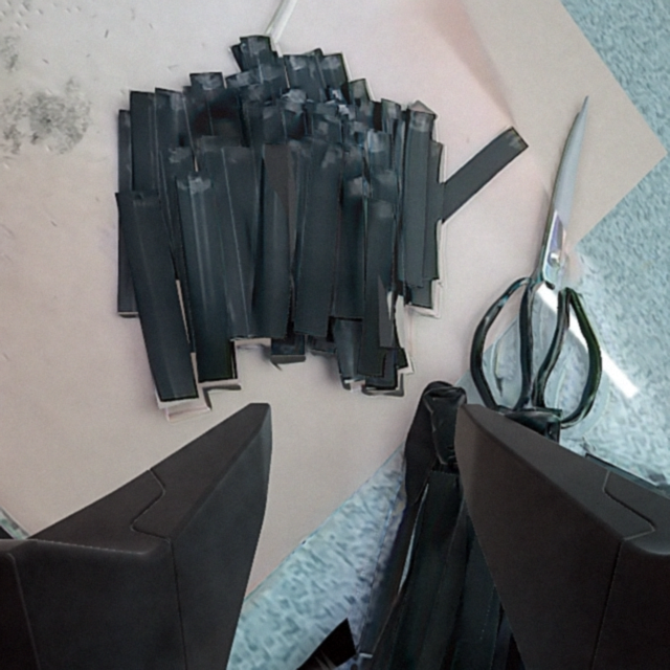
What's the distance to the surface at (211, 215) from the camera position? In inches, please. Write numbers in words.
twelve inches
I want to know how far the surface at (95, 235) is from the camera. In inches, please. Write numbers in words.
twelve inches
Which is at less depth: the surface at (401, 5) or the surface at (639, 515)?
the surface at (639, 515)
